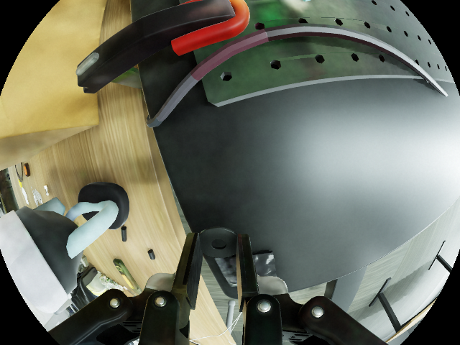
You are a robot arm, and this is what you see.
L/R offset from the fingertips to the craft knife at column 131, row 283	21 centimeters to the left
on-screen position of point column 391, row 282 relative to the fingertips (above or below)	Below
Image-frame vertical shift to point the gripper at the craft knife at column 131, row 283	Down
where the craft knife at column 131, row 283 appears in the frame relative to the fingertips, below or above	Below
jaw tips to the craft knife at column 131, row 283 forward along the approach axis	9 centimeters
